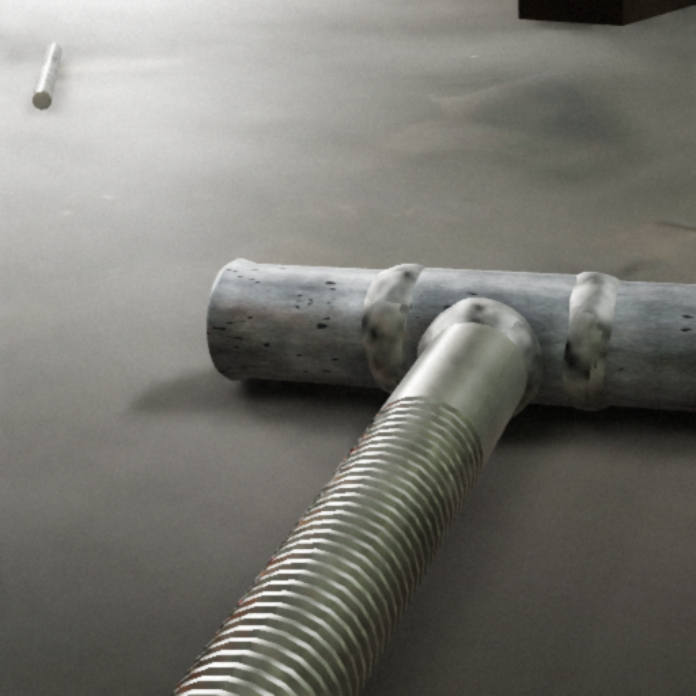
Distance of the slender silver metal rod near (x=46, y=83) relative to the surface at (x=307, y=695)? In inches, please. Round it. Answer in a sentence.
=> The surface at (x=307, y=695) and the slender silver metal rod near (x=46, y=83) sit about 21 inches from each other.
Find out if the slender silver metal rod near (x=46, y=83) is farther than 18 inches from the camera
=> yes
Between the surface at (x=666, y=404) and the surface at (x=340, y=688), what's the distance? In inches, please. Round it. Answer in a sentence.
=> As the crow flies, the surface at (x=666, y=404) to the surface at (x=340, y=688) is 5 inches.
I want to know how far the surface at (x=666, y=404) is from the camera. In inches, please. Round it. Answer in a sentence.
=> The surface at (x=666, y=404) lies at roughly 12 inches from the camera.
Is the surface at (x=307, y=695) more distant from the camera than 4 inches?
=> yes
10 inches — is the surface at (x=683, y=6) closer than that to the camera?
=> no
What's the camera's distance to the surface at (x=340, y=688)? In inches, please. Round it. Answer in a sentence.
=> The distance between the lens and the surface at (x=340, y=688) is 8 inches.
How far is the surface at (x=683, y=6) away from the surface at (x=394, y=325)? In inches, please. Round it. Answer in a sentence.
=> The surface at (x=394, y=325) lies at a distance from the surface at (x=683, y=6) of about 22 inches.
